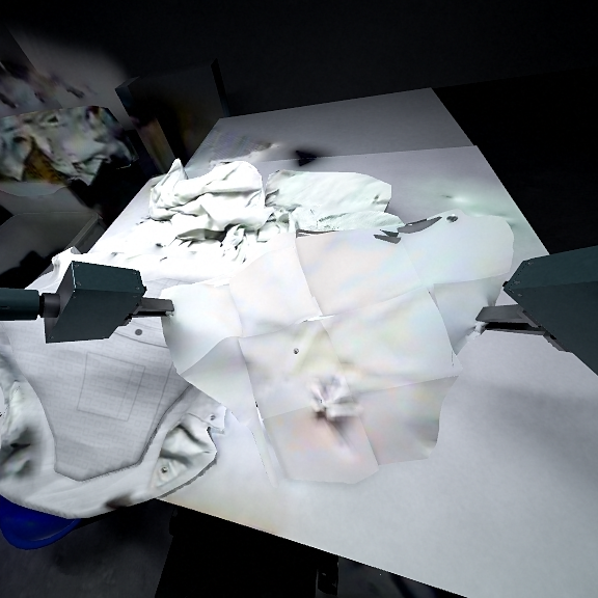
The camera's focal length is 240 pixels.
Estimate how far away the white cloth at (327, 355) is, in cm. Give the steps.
Physical span ≈ 48.7 cm
Edge pixels: (180, 375), (477, 336)
Apparent span = √((477 - 180)² + (375 - 336)²) = 300 px
Distance from the camera = focal length × physical span / apparent span = 240 × 48.7 / 300 = 39.0 cm
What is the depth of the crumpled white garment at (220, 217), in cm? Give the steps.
Physical span ≈ 13.2 cm
Edge pixels: (220, 197), (220, 239)
Apparent span = 239 - 197 = 42 px
Distance from the camera = focal length × physical span / apparent span = 240 × 13.2 / 42 = 75.4 cm
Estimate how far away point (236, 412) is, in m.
0.42
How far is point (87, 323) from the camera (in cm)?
35.4
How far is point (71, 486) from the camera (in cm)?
46.9
